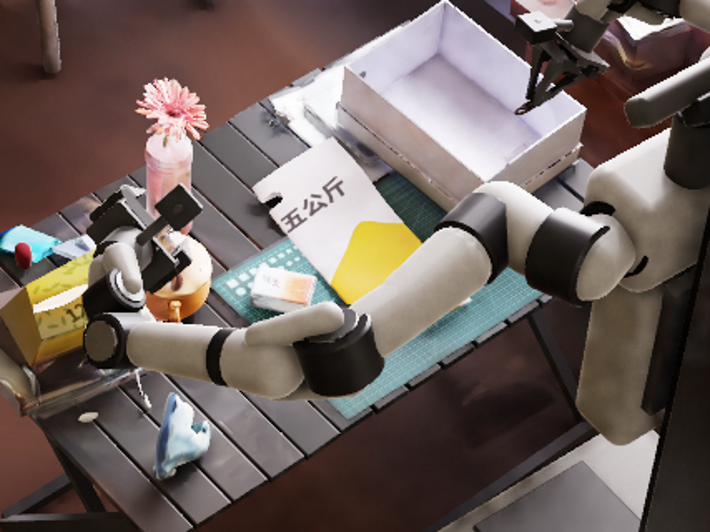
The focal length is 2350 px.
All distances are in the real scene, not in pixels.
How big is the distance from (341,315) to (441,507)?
1083 mm

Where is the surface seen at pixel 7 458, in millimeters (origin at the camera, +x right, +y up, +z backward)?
(-522, -288, -3532)

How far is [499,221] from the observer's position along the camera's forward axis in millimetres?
2573

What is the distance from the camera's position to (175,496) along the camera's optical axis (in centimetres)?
292.6

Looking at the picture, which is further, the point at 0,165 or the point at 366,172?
the point at 0,165

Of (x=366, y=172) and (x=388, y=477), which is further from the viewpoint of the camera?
(x=388, y=477)

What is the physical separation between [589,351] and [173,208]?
52.0cm

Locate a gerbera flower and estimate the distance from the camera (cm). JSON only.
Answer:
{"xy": [168, 113], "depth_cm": 305.5}

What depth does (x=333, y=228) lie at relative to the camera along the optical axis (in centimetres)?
321.0

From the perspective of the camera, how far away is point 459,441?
3583 mm

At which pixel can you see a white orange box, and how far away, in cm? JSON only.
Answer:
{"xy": [265, 295], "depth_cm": 310.9}

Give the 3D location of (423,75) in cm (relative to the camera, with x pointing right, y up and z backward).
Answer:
(9.9, 27.6, -340.2)

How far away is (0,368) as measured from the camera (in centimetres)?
301.4

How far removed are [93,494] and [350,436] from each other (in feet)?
1.74

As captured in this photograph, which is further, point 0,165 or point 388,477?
point 0,165

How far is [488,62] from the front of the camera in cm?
334.8

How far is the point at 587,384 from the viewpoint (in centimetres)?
282.2

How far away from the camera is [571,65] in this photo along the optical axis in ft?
10.23

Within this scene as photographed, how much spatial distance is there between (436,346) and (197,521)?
0.42m
